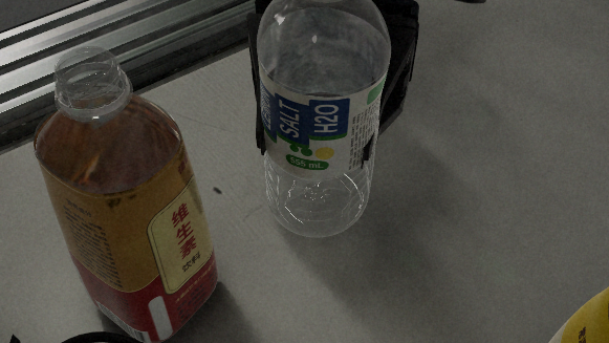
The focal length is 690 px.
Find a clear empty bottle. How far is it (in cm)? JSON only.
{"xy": [306, 27], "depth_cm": 32.7}
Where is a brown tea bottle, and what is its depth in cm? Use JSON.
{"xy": [146, 240], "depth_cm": 33.5}
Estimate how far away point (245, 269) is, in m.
0.443
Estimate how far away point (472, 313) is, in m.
0.429
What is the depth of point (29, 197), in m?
0.473
